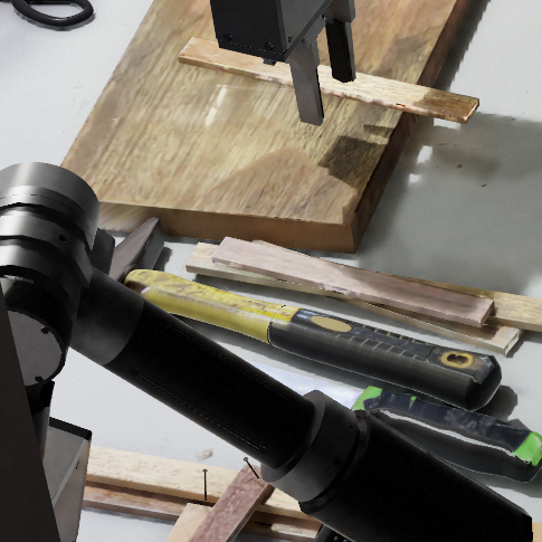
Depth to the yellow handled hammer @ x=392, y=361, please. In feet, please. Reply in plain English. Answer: Depth: 6.9ft.
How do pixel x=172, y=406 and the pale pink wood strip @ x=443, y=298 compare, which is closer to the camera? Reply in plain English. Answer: That's pixel x=172, y=406.
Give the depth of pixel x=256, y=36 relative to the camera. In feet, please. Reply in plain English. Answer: 6.9ft, roughly.
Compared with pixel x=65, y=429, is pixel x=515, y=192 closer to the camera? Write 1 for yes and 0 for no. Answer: 0
